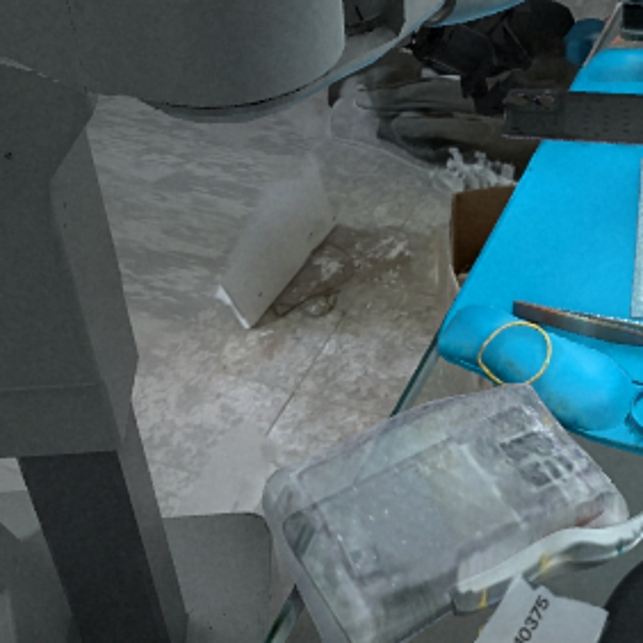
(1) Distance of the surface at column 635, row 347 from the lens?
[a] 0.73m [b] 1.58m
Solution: a
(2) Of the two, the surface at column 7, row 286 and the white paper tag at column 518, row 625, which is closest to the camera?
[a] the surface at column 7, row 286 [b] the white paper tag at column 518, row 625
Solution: b
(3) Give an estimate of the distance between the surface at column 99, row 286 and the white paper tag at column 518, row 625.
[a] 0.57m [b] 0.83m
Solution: b
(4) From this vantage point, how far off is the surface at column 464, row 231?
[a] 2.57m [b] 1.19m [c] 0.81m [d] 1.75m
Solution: a
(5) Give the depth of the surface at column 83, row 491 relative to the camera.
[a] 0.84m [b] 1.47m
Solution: b
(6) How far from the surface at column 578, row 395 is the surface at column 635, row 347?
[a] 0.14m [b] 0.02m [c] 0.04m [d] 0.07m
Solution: d
